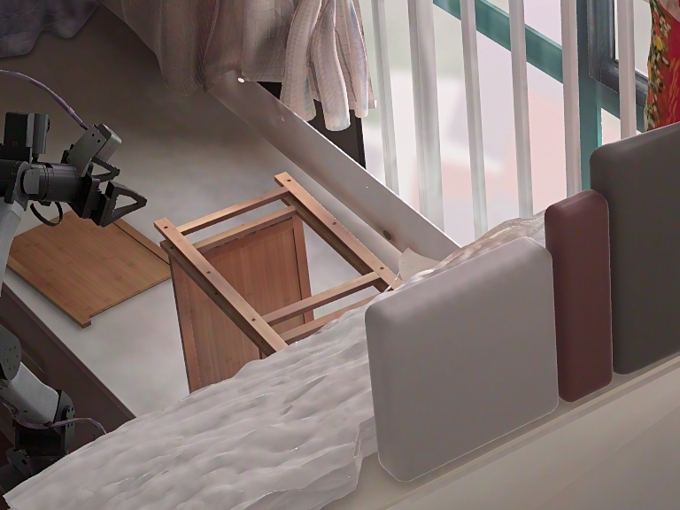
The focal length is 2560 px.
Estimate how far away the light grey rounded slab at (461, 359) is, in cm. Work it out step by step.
Physical size ~ 23.9 cm
Edge pixels: (372, 400), (554, 318)
Size in the image = sqrt((554 - 372)**2 + (400 - 318)**2) = 200 px
Depth = focal length * physical size / size in the image = 2560 * 23.9 / 200 = 305.9 cm
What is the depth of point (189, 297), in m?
3.912
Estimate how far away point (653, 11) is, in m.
3.083
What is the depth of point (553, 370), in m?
3.040
